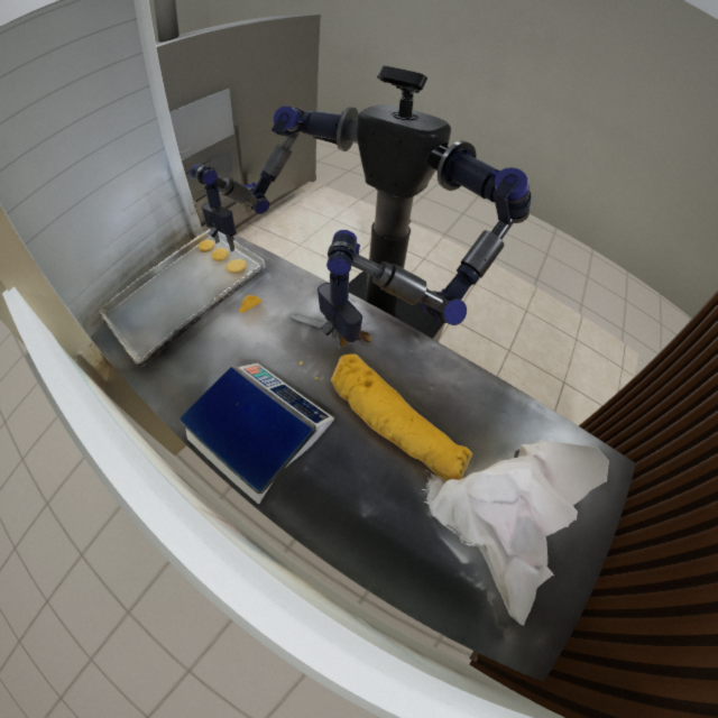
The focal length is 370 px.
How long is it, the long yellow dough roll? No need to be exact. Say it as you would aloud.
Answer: forty-nine centimetres
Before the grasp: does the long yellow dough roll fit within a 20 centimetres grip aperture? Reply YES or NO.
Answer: YES
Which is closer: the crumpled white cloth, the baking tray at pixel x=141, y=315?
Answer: the crumpled white cloth
